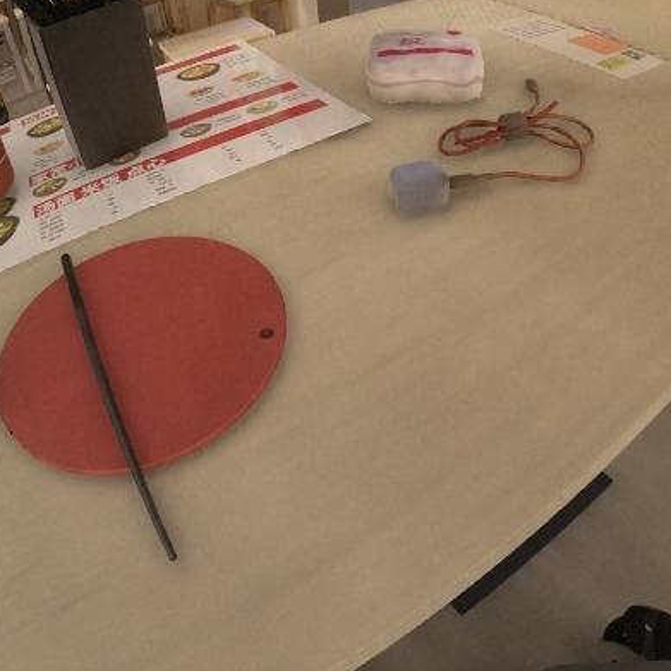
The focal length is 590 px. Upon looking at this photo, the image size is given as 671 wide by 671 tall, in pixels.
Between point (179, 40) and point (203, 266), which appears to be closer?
point (203, 266)

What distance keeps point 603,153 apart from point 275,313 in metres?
0.29

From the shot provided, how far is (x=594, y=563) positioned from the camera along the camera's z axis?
2.931ft

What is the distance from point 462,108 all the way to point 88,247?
326mm

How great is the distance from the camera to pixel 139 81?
0.43m

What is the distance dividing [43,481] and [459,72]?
0.43 metres

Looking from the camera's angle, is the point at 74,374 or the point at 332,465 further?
the point at 74,374

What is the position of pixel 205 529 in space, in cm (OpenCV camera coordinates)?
(-5.6, 8.3, 23.8)

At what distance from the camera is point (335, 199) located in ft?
1.28

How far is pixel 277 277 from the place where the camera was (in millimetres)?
342

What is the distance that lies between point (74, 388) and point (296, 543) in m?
0.14

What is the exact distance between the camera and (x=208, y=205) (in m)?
0.40

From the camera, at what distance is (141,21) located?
0.40 m

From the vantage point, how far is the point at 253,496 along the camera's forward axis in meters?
0.25

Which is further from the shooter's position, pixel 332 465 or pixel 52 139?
pixel 52 139

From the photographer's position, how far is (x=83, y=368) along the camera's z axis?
29.9cm

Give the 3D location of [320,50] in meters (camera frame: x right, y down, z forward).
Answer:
(-0.020, -0.316, 0.598)
